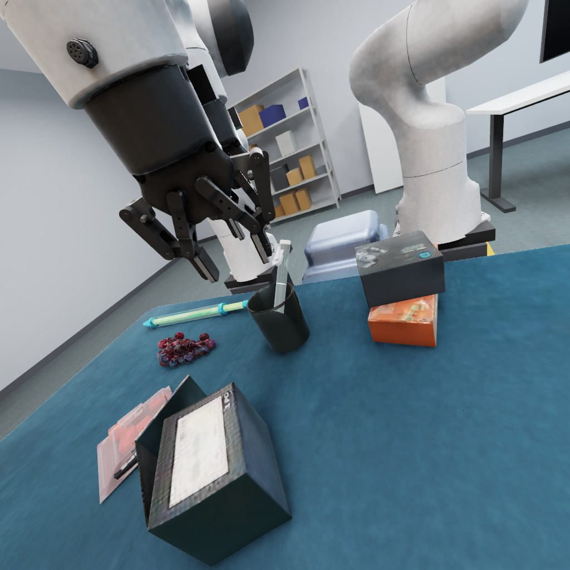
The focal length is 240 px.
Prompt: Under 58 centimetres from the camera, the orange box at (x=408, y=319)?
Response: yes

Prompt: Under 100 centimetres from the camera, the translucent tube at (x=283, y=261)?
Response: yes

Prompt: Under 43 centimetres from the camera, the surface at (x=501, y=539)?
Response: yes

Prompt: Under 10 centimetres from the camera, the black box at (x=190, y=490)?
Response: no

